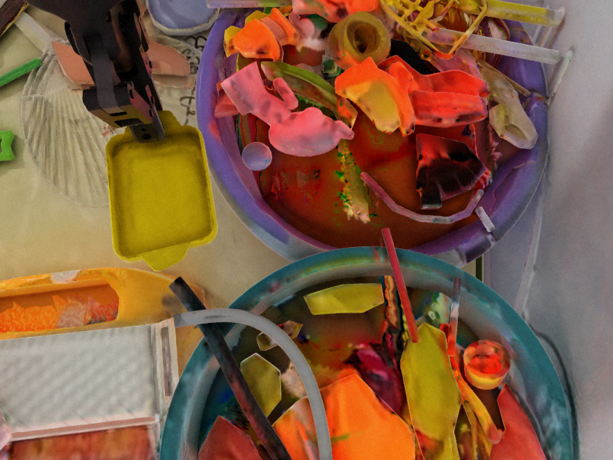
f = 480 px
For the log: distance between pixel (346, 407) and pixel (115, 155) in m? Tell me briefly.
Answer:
roughly 0.291 meters
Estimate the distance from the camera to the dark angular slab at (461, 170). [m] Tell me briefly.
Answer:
The depth is 0.443 meters.
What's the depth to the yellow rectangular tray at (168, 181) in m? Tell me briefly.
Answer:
0.357 meters from the camera.
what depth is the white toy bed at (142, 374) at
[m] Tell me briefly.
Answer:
Maybe 0.402 meters.
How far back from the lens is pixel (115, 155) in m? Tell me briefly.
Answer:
Looks like 0.362 meters.
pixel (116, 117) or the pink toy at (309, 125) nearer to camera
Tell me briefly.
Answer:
It's pixel (116, 117).
